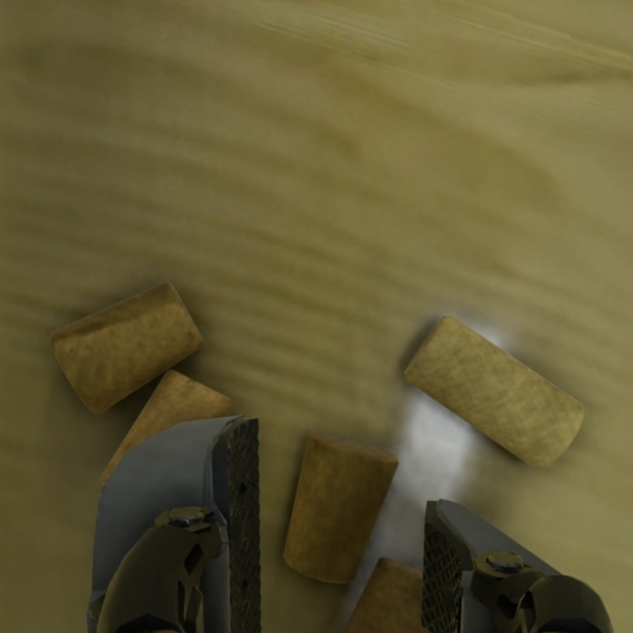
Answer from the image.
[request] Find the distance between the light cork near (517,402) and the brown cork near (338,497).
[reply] Looks like 4.6 cm.
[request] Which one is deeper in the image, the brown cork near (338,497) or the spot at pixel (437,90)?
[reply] The spot at pixel (437,90) is farther.
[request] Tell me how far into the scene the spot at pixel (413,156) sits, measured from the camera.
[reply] Around 20.8 cm.
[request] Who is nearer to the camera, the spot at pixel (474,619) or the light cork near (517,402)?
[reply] The spot at pixel (474,619) sits closer.
